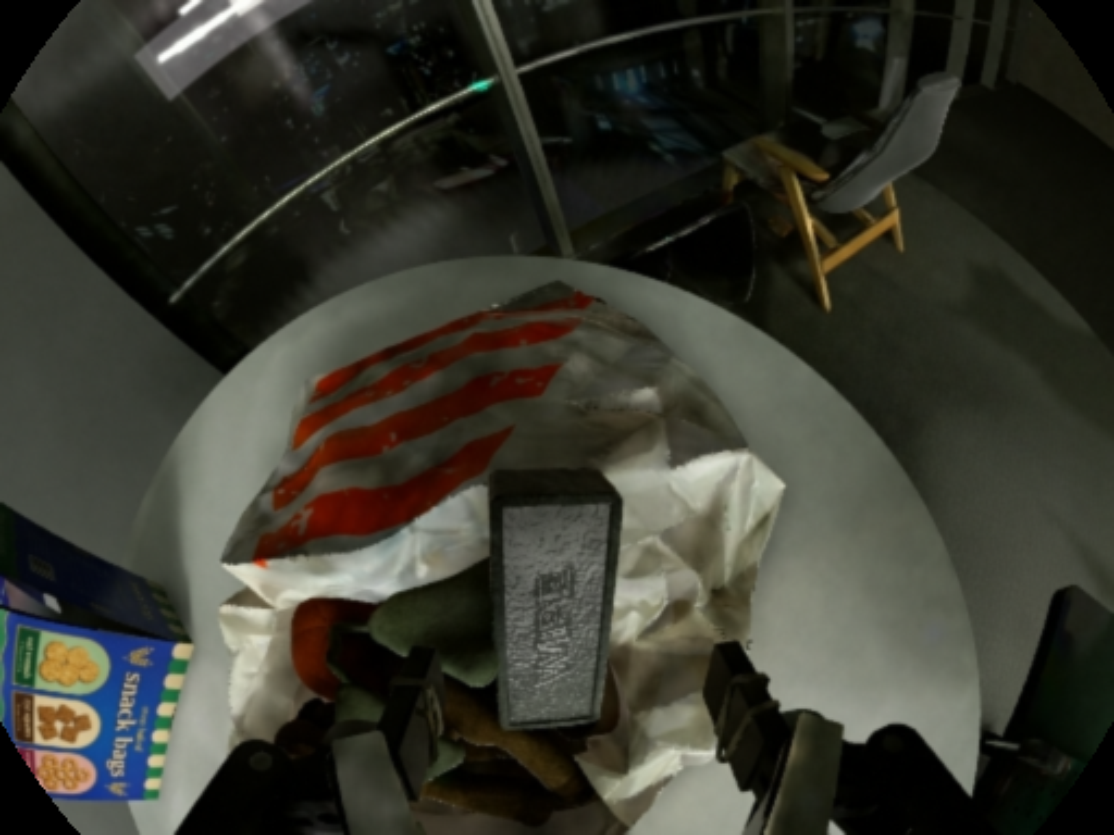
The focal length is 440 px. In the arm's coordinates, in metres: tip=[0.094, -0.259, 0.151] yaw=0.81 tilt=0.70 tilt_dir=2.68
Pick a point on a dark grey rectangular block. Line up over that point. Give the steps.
Dark grey rectangular block: pixel (573, 516)
Where the gripper would land: (606, 650)
Offset right in the picture ≈ -0.005 m
Offset up in the picture ≈ 0.050 m
Picture right, in the arm's axes = (cos(yaw), sin(yaw)) = (cos(0.81), sin(0.81)) = (0.689, 0.724)
Picture up, in the arm's axes = (-sin(yaw), cos(yaw)) = (-0.724, 0.689)
Move = offset right · picture right + offset up · picture up = -0.005 · (0.689, 0.724) + 0.050 · (-0.724, 0.689) = (-0.040, 0.031) m
Target = tip + move = (0.094, -0.259) + (-0.040, 0.031) = (0.054, -0.228) m
Length of the move = √((-0.040)² + 0.031²) = 0.051 m
Lined up before moving (within 0.02 m)? 0.051 ≥ 0.02, so no
